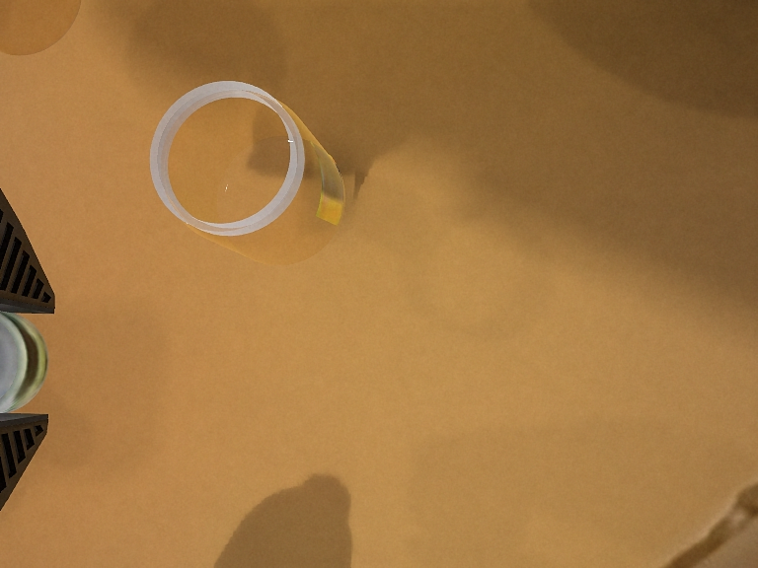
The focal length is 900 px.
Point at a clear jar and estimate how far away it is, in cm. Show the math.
Position in the image: (293, 185)
Edge pixels: (206, 238), (292, 110)
Size in the image = √((292 - 206)² + (238 - 110)²) = 154 px
Real size ≈ 4.1 cm
Depth = focal length × real size / size in the image = 900 × 4.1 / 154 = 24.0 cm
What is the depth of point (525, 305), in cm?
27.6
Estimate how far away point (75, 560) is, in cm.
28.8
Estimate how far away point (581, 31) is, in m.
0.28
